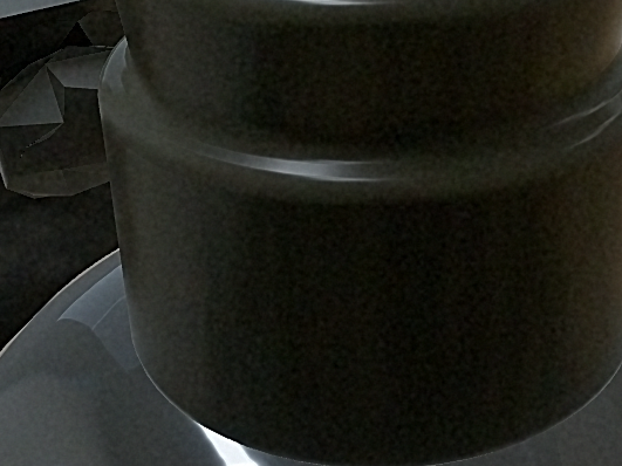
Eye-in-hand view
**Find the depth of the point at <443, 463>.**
6.2 cm

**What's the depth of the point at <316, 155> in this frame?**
5.5 cm

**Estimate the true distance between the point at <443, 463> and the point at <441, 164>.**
1.6 cm

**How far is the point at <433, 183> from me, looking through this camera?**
5.4 cm

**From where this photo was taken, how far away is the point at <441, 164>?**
5.5 cm

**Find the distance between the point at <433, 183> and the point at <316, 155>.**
0.5 cm

